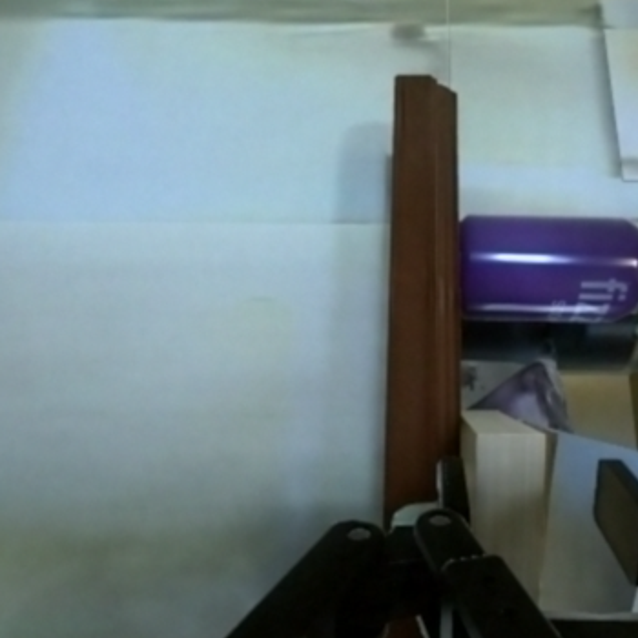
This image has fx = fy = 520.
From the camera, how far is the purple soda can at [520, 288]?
Roughly 0.303 m from the viewpoint.
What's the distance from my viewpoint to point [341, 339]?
Roughly 0.354 m from the viewpoint.
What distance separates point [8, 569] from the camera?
0.327 m or so.
